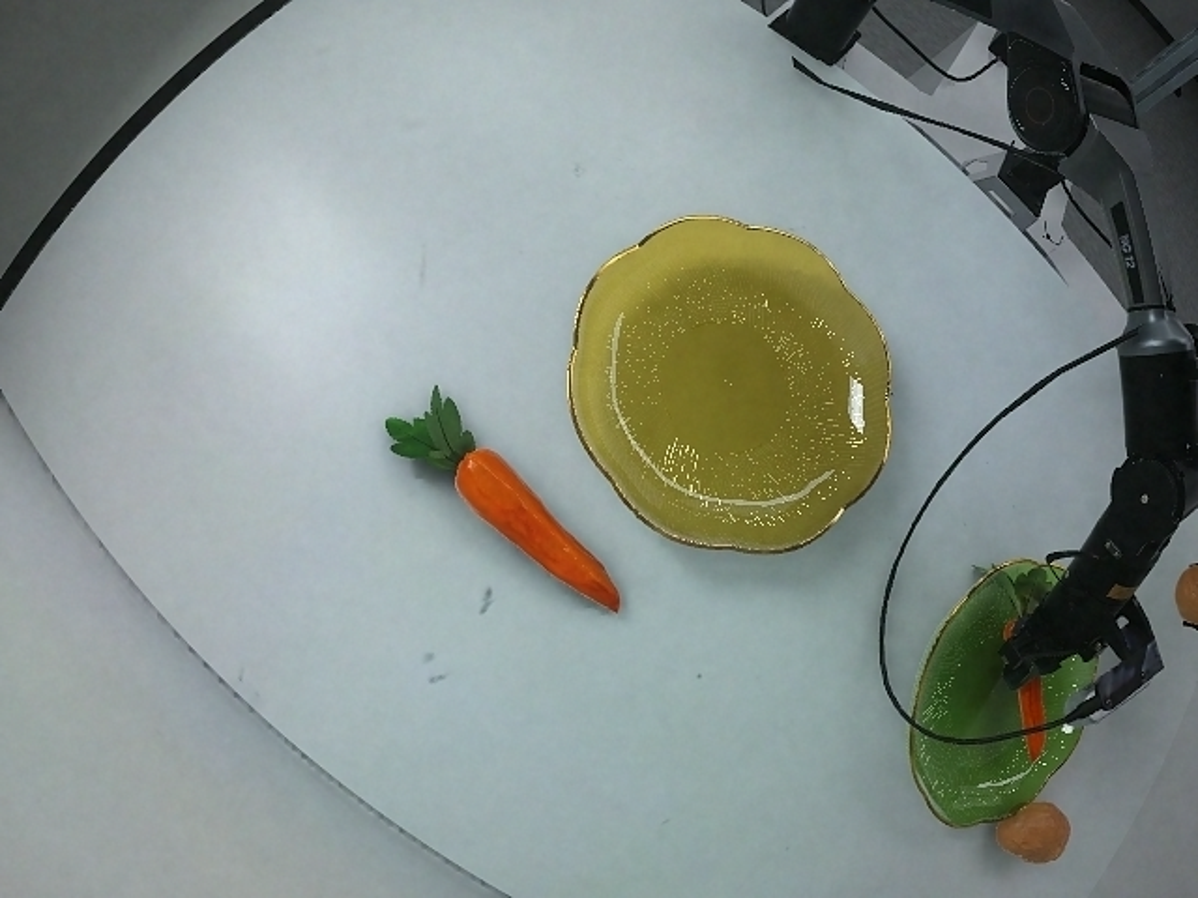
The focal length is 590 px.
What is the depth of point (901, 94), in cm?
60.2
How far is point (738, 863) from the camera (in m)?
0.386
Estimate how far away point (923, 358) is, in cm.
46.3
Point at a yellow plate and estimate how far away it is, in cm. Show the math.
Location: (729, 363)
Endpoints: (625, 250), (834, 521)
Size in pixels = √((834 - 625)² + (521 - 250)²) = 342 px
Actual size ≈ 24.5 cm
Depth = focal length · actual size / size in pixels = 590 · 24.5 / 342 = 42.3 cm
